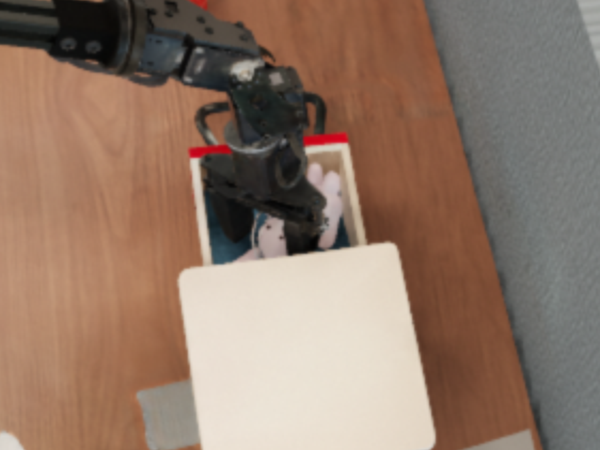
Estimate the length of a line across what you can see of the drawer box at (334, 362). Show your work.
Actual size ≈ 15.2 cm
Edges: (192, 389), (418, 347)
Size in the image = √((418 − 192)² + (389 − 347)²) = 230 px
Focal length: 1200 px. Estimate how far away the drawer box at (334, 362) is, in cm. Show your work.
Depth = focal length × actual size ÷ size in the image = 1200 × 15.2 ÷ 230 = 79.3 cm
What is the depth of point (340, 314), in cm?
81.2
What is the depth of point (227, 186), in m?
0.830
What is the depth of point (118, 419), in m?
0.871
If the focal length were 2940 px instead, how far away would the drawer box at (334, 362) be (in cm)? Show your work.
Depth = focal length × actual size ÷ size in the image = 2940 × 15.2 ÷ 230 = 194.3 cm
